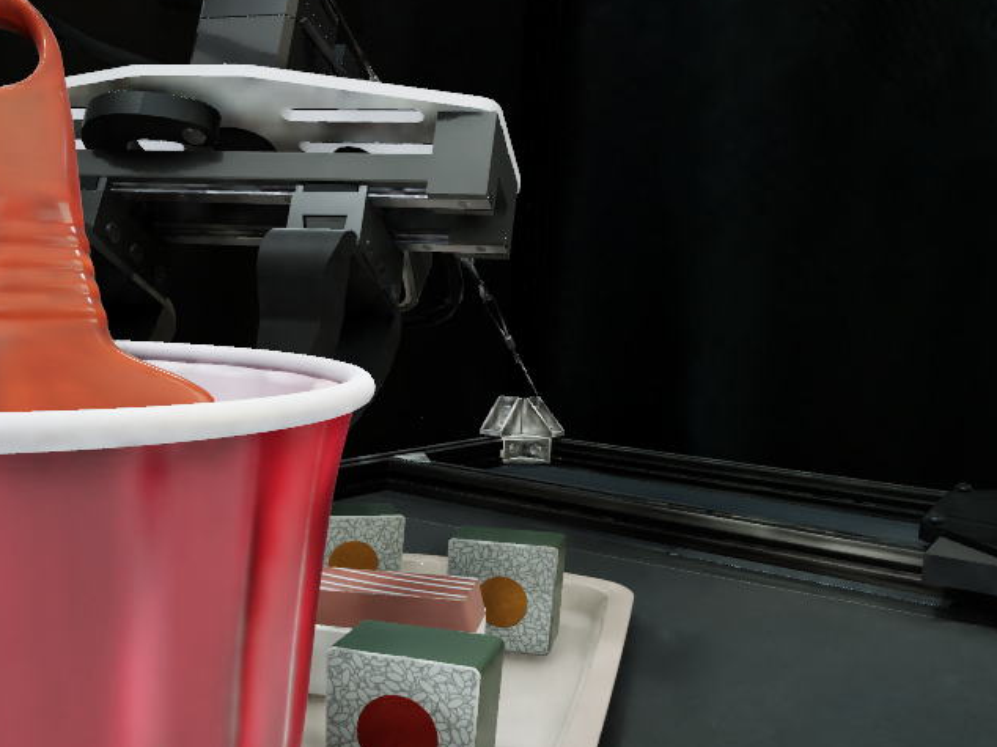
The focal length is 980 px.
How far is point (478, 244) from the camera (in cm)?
26.0
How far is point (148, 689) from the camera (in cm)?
10.8
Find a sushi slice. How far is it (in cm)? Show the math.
Location: (398, 711)
Endpoints: (325, 709), (496, 730)
Size in the image = √((496 - 325)² + (730 - 709)²) = 172 px
Physical size ≈ 4.1 cm
Depth = focal length × physical size / size in the image = 980 × 4.1 / 172 = 23.4 cm
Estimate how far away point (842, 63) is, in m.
0.625
